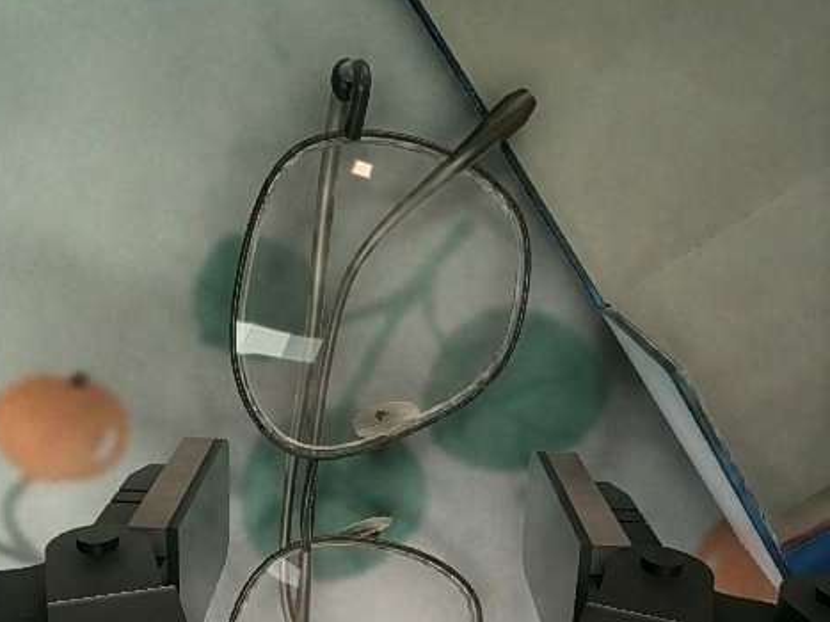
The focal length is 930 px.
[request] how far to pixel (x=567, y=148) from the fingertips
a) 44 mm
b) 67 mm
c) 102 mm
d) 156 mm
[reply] b) 67 mm
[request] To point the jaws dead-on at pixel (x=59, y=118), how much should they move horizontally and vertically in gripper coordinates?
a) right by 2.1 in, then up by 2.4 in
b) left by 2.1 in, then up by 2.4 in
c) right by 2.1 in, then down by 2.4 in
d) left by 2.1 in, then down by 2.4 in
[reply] b) left by 2.1 in, then up by 2.4 in
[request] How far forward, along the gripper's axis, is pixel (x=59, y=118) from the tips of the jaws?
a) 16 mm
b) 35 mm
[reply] a) 16 mm
